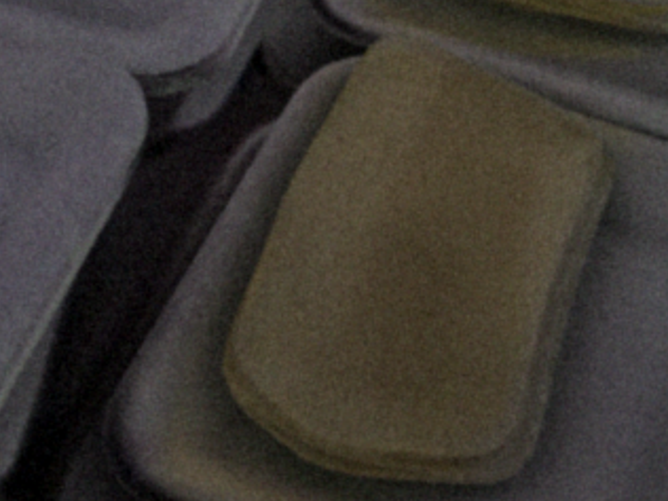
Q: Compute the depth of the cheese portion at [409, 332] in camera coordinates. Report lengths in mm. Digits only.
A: 332
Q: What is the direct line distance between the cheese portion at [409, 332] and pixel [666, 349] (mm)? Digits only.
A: 66
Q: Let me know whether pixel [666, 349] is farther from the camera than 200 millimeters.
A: yes
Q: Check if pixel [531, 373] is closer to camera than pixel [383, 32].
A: yes
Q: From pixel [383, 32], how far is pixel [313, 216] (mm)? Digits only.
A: 71
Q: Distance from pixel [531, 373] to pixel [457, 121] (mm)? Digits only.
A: 71
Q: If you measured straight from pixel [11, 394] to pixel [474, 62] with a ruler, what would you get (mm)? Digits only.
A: 148
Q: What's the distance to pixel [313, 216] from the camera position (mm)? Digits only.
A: 348
